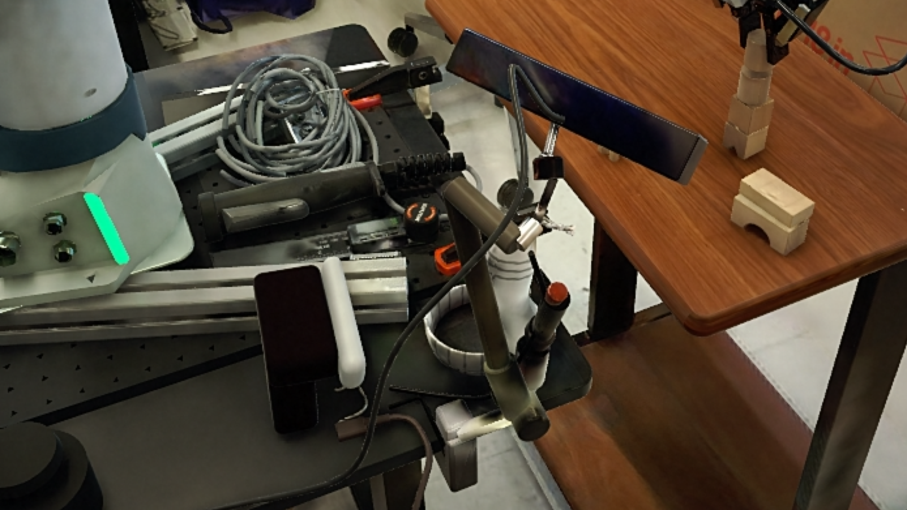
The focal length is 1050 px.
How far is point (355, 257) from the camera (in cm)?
88.1
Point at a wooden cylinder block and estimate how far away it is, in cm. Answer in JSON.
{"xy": [758, 60], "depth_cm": 95.5}
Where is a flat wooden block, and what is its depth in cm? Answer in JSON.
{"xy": [781, 201], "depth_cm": 90.5}
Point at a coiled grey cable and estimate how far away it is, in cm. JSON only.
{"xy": [346, 127], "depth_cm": 103.7}
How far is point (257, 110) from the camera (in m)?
1.031
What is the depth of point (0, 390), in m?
0.820
